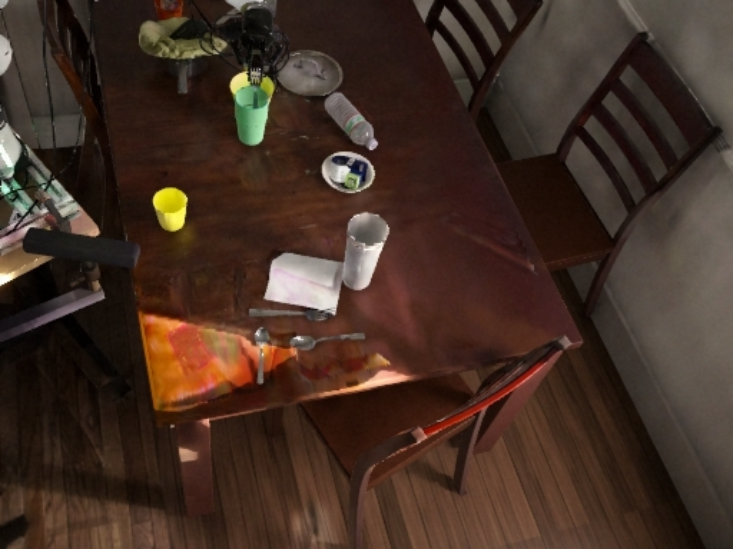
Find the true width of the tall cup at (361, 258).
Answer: Close to 0.07 m.
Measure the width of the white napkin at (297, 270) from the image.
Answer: Looks like 0.17 m.
